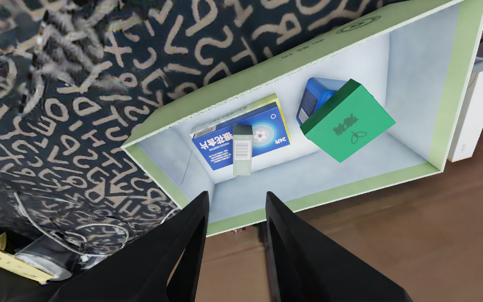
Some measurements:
- Quick question, how long is the grey green pack? Answer in m.
= 0.063
- Is the breadth of the grey green pack smaller than 0.048 m?
= Yes
- Camera-to-green small carton near (352, 121) range? Answer in m.
= 0.165
- Tell which is farther away: the blue medicine carton near (209, 141) or the grey green pack.
= blue medicine carton
